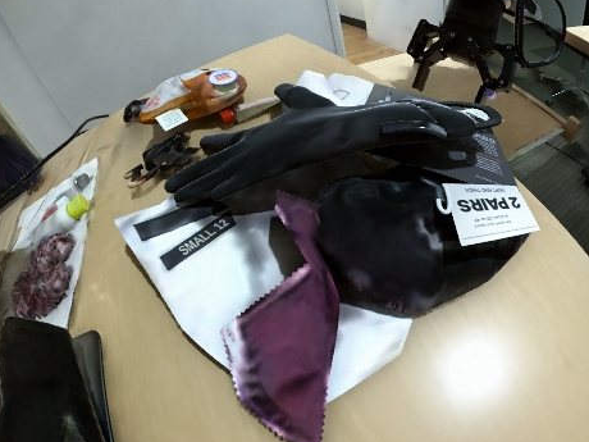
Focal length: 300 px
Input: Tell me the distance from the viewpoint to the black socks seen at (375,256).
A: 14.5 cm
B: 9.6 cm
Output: A
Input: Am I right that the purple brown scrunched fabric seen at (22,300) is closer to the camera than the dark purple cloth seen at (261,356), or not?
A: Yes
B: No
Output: B
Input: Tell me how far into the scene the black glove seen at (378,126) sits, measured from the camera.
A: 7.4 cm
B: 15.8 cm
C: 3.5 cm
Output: B
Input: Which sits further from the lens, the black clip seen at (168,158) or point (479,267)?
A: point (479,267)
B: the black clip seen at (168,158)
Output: B
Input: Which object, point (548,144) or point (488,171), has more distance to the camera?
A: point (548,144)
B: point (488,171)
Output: A
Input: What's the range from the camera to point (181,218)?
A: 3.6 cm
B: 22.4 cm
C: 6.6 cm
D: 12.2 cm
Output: B
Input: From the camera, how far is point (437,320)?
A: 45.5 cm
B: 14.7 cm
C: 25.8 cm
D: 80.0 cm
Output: B
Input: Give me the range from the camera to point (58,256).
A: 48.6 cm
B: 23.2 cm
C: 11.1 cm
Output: B
